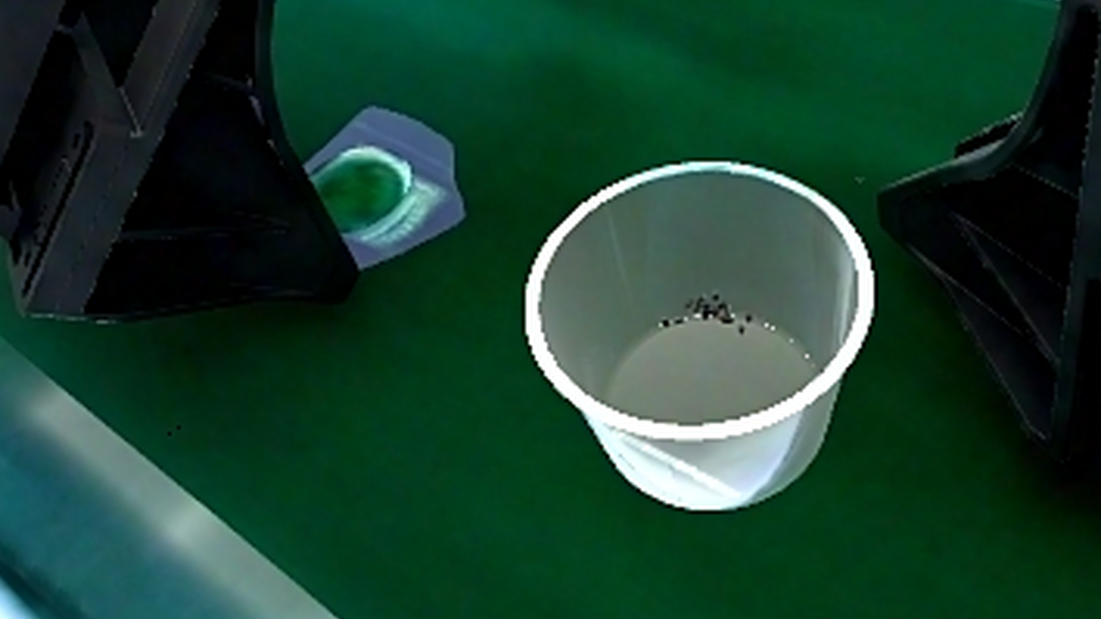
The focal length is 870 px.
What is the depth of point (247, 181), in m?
0.214
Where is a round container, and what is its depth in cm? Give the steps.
Pixel: (608, 281)
Endpoints: (628, 478), (752, 168)
Apparent size = sqrt((752 - 628)^2 + (478 - 168)^2) = 334 px
Actual size ≈ 7.6 cm
Depth = focal length * actual size / apparent size = 870 * 7.6 / 334 = 19.8 cm
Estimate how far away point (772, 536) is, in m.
0.198
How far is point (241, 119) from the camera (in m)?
0.203
